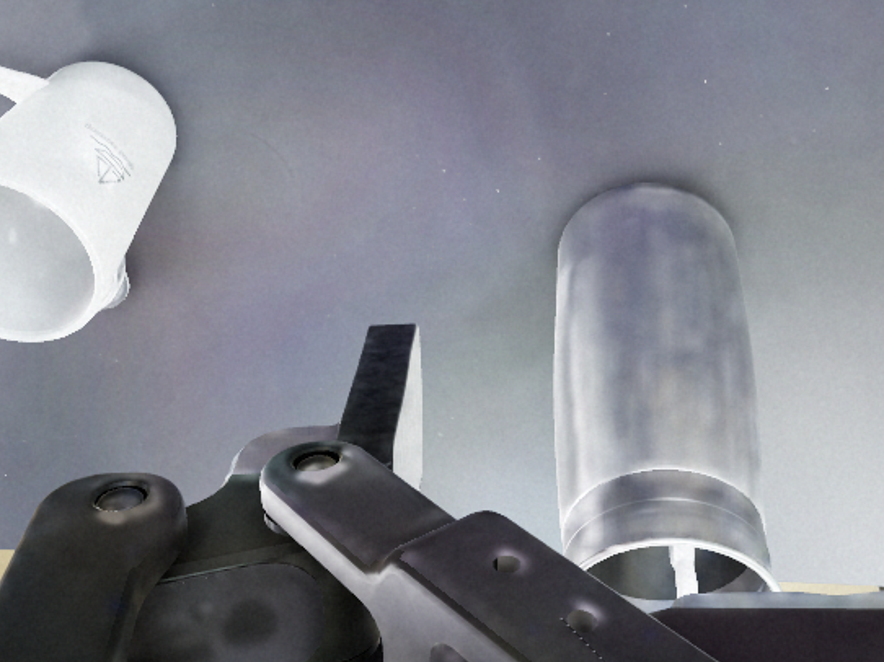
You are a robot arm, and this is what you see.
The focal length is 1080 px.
In the wrist camera view, aligning the jaws with the spot at pixel 733,0 takes a move of 75 millimeters right and 11 millimeters up.
The side offset from the fingertips to the white mug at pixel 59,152 works out to 217 millimeters left.
Depth-wise, along the approach, the white mug lies in front of the fingers by 291 millimeters.
